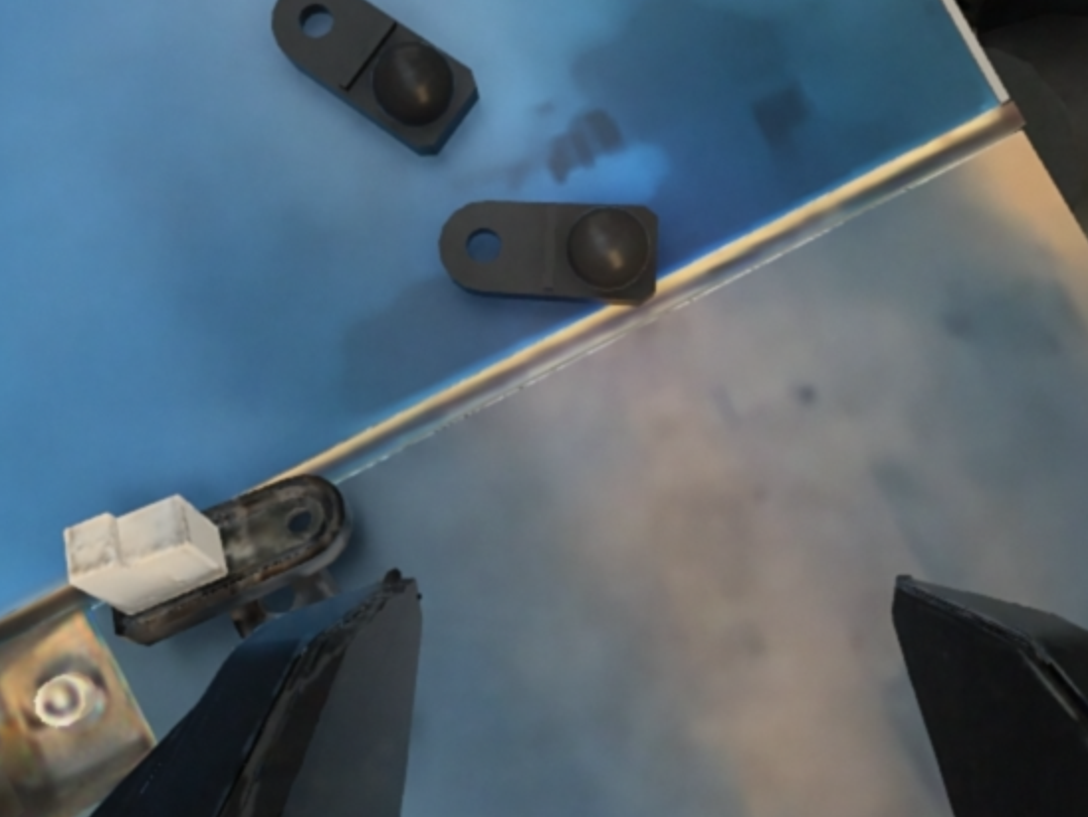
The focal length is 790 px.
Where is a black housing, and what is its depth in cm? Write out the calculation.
Location: (599, 268)
Edge pixels: (440, 249), (657, 256)
Apparent span = sqrt((657 - 440)**2 + (256 - 249)**2) = 217 px
Real span ~ 4.3 cm
Depth = focal length * real span / apparent span = 790 * 4.3 / 217 = 15.7 cm
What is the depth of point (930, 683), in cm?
8.7
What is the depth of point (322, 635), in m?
0.07
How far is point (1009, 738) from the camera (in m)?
0.07
